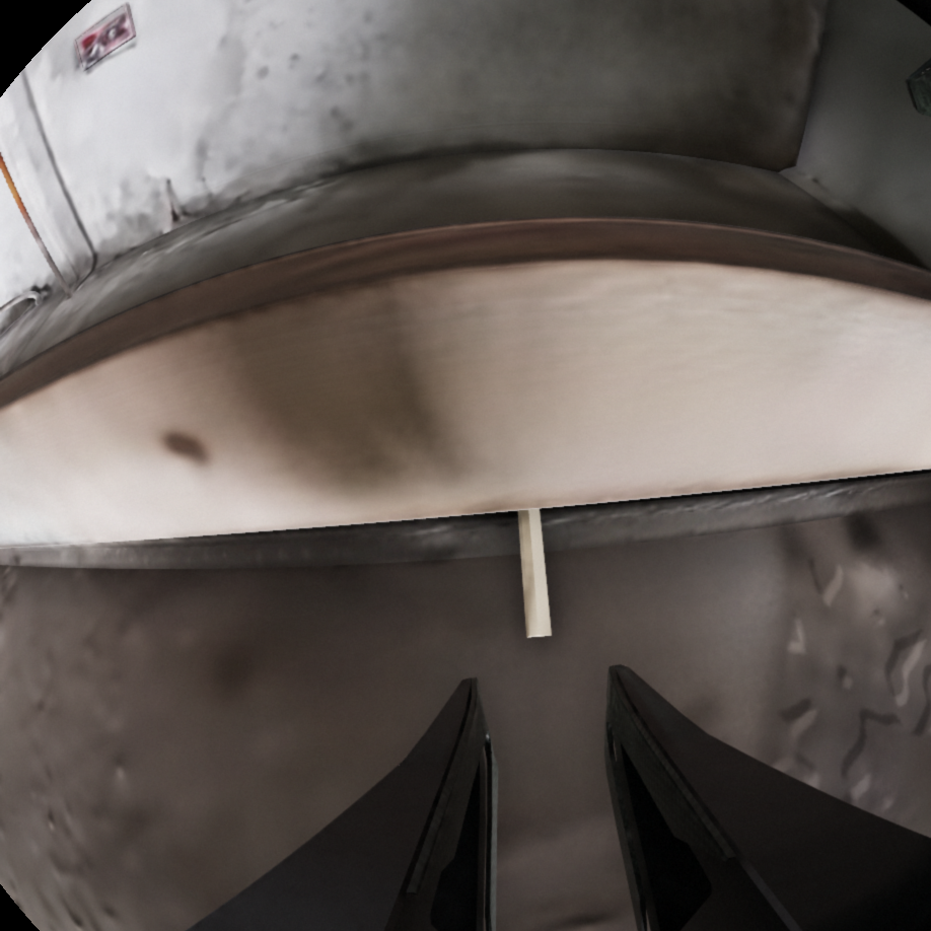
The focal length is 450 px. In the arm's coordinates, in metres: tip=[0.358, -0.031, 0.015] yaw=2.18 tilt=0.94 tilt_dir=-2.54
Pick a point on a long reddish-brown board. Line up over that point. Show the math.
Long reddish-brown board: pixel (750, 334)
Where the gripper would land: (539, 715)
Error right in the picture ≈ 0.059 m
Error up in the picture ≈ 0.069 m
Picture right, in the arm's axes = (cos(yaw), sin(yaw)) = (cos(2.18), sin(2.18)) = (-0.572, 0.820)
Picture up, in the arm's axes = (-sin(yaw), cos(yaw)) = (-0.820, -0.572)
Move = error right · picture right + error up · picture up = 0.059 · (-0.572, 0.820) + 0.069 · (-0.820, -0.572) = (-0.090, 0.009) m
Goal = tip + move = (0.358, -0.031) + (-0.090, 0.009) = (0.268, -0.022) m
Length of the move = √((-0.090)² + 0.009²) = 0.090 m
Lined up before moving (within 0.02 m)? 0.090 ≥ 0.02, so no
